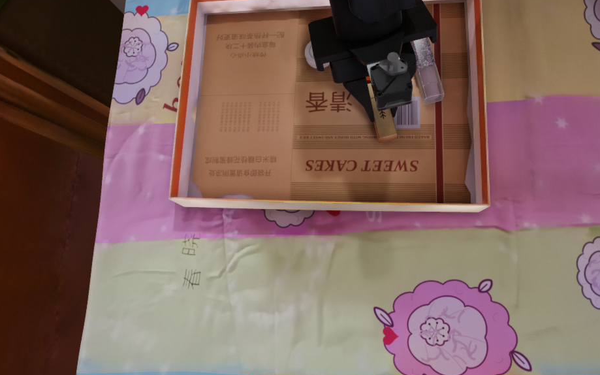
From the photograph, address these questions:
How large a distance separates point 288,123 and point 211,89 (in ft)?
0.320

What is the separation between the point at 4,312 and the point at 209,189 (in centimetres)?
43.8

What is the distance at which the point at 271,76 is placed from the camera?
48.4cm

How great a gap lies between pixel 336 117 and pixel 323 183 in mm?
71

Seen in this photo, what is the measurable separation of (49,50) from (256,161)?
23.74 inches

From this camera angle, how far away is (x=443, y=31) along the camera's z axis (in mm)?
461

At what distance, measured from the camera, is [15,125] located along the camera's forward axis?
69.1 cm

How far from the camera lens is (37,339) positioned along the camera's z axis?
74.0 centimetres

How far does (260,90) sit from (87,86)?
0.657m

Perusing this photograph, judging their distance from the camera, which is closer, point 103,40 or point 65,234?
point 65,234

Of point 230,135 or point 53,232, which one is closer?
point 230,135

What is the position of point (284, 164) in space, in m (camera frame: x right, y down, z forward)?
(-0.016, -0.024, 0.463)

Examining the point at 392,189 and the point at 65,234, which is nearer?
the point at 392,189

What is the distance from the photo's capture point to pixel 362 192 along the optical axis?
0.444m

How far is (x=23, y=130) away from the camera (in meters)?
0.708

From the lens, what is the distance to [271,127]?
47.3 centimetres

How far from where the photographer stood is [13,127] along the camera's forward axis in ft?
2.256

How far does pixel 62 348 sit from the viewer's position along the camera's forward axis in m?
0.799

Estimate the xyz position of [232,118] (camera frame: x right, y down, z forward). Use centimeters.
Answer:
(-7.3, -7.5, 48.2)

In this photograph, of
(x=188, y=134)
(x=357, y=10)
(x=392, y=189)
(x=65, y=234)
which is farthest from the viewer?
(x=65, y=234)

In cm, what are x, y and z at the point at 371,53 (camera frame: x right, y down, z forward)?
(5.6, -10.4, 34.2)

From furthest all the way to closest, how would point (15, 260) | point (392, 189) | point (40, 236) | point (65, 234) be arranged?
point (65, 234)
point (40, 236)
point (15, 260)
point (392, 189)

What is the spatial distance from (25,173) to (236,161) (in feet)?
1.433
